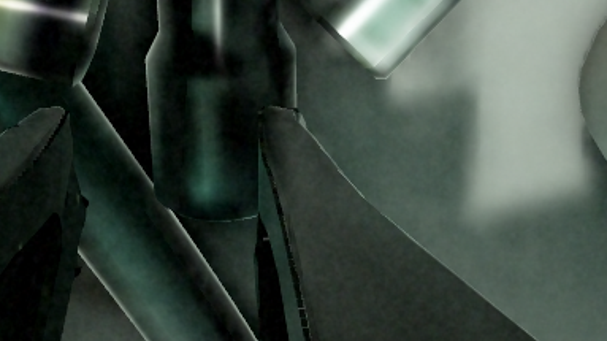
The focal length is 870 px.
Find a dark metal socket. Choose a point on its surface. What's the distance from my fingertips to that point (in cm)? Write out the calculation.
Where the fingertips would meet: pixel (167, 148), depth ≈ 11.4 cm
Dark metal socket: pixel (214, 89), depth ≈ 11.6 cm
Forward = object depth - fingertip depth = 11.6 - 11.4 = 0.2 cm
Right of the fingertips ≈ 0.6 cm
Down from the fingertips ≈ -0.8 cm
Distance = sqrt(forward^2 + right^2 + down^2) = sqrt(0.2^2 + 0.6^2 + (-0.8)^2) = 1.0 cm
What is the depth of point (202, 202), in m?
0.122
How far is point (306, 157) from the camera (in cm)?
9.2
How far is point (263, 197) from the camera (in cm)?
9.3
